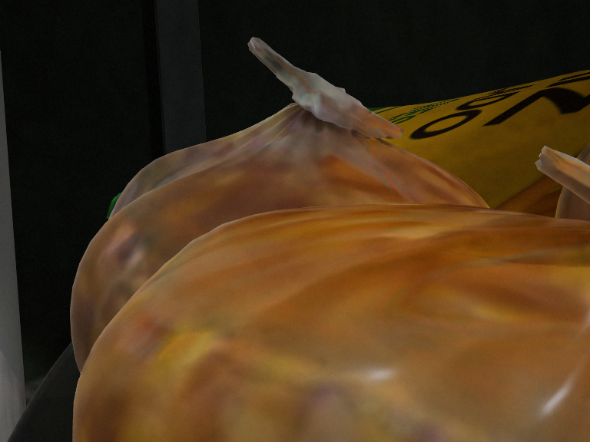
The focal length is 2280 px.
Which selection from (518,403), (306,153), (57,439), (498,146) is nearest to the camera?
(518,403)

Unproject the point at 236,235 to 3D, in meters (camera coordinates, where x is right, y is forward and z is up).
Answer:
(-0.015, 0.596, -0.004)

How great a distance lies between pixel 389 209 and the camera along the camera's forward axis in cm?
59.3

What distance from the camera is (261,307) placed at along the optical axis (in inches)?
21.32

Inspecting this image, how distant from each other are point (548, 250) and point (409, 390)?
0.06 m

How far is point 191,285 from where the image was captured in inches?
22.27

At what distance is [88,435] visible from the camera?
1.837 ft

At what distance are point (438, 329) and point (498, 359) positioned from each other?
0.02 metres

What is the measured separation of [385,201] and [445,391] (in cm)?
22.5

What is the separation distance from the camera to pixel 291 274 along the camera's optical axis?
550mm

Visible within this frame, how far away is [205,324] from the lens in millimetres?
544

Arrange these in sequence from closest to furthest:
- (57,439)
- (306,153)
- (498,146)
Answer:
(306,153) < (57,439) < (498,146)

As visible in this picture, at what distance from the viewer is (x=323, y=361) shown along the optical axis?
1.724 ft

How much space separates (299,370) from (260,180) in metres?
0.22

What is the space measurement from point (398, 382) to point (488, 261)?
0.156ft

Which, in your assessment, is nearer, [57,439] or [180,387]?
[180,387]

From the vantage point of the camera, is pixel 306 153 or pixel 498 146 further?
pixel 498 146

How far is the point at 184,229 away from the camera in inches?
28.69

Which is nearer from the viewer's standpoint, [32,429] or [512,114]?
[32,429]

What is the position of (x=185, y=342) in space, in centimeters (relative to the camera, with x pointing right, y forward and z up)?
(-2.6, 54.3, -2.9)

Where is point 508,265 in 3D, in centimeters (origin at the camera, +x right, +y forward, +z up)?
(5.1, 54.7, -1.1)

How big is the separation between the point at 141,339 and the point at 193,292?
0.02 metres

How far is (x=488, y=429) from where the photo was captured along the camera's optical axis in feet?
1.68
